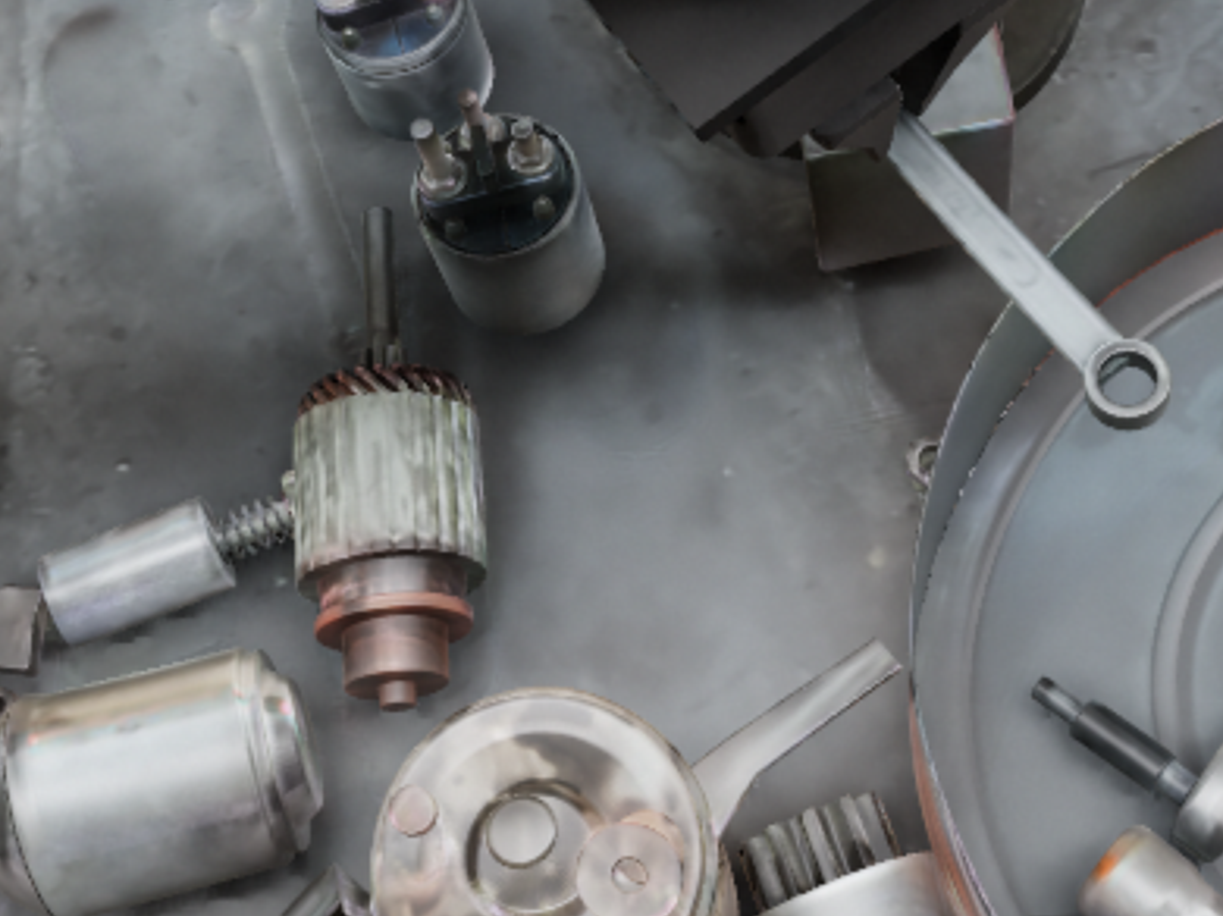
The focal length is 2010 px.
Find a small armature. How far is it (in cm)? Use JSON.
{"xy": [393, 625], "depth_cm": 55.2}
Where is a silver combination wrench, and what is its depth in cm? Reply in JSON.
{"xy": [964, 211], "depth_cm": 47.7}
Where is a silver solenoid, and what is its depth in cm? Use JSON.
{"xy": [399, 23], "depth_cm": 62.4}
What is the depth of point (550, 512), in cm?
60.6
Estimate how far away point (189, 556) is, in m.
0.580
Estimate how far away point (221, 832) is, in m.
0.523
